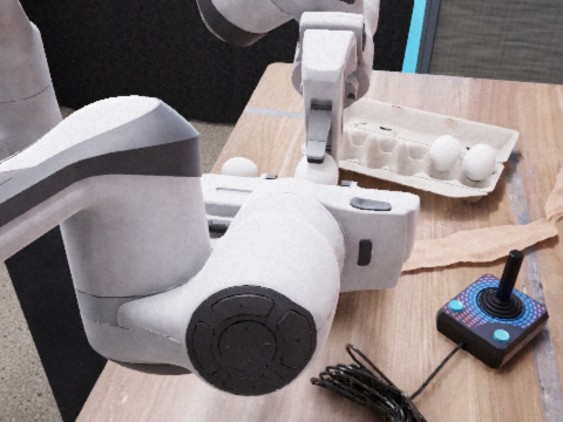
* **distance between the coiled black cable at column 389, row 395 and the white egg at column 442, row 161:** 409 mm
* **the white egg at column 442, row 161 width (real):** 41 mm
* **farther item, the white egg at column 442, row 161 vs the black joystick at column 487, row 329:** the white egg
